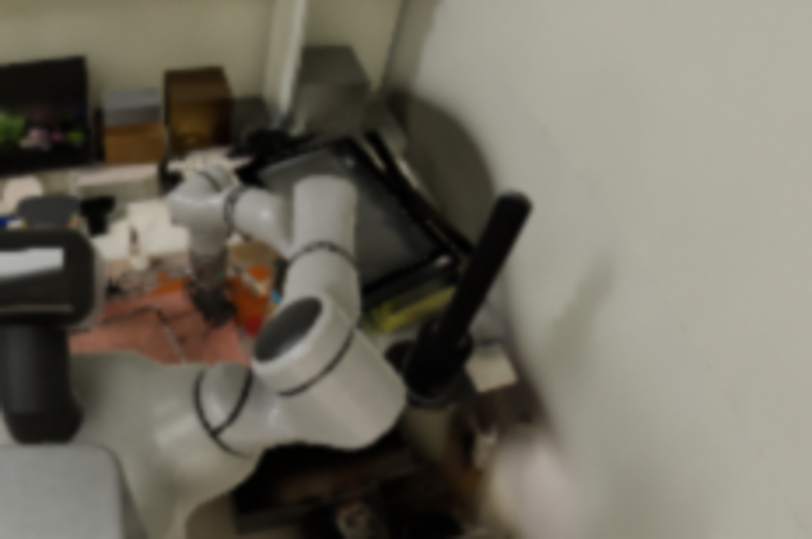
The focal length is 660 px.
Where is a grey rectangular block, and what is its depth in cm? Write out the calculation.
Position in the image: (316, 110)
Edge pixels: (326, 132), (338, 45)
Apparent span = sqrt((338 - 326)^2 + (132 - 45)^2) = 88 px
Actual span ≈ 20.0 cm
Depth = focal length * actual span / apparent span = 660 * 20.0 / 88 = 150.0 cm
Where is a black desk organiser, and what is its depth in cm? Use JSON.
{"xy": [8, 89], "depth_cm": 117.6}
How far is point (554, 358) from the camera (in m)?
1.070
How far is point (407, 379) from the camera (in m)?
1.073
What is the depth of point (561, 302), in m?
1.036
